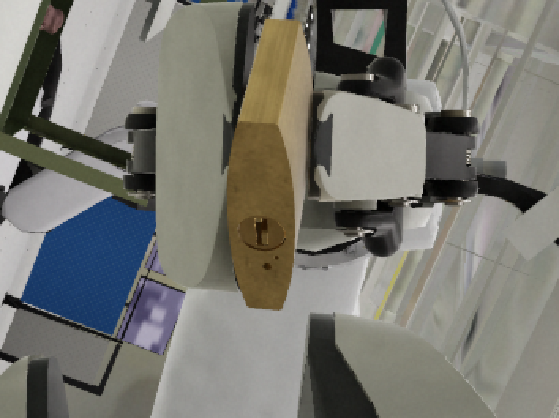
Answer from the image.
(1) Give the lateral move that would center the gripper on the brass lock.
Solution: Right by 0.5 inches
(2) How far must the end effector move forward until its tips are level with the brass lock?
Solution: 1.9 inches
